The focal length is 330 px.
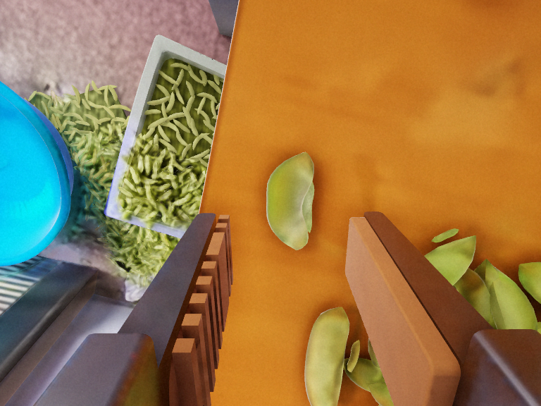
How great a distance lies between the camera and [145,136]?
2.243 feet

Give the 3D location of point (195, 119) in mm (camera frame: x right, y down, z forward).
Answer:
(-161, -179, 704)

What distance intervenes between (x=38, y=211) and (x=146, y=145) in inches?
17.10

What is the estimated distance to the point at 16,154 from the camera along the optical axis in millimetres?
831

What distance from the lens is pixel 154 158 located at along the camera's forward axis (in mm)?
697

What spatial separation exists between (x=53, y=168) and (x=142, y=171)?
0.32 metres

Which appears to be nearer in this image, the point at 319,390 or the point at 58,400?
the point at 58,400

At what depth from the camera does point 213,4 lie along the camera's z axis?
490 millimetres

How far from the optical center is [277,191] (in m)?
0.08

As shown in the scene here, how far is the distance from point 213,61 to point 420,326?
2.277 feet

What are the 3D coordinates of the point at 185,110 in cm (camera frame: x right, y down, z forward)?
(-17.7, -19.4, 68.8)

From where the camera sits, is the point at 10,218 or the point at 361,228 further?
the point at 10,218

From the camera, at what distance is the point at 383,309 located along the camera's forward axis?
0.05 m

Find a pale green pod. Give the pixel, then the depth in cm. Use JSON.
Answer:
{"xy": [320, 368], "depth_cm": 10.2}

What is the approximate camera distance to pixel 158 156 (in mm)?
694

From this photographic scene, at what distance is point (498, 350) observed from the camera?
3.0 centimetres

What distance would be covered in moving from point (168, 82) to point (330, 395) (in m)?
0.68

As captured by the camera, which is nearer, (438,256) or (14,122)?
(438,256)
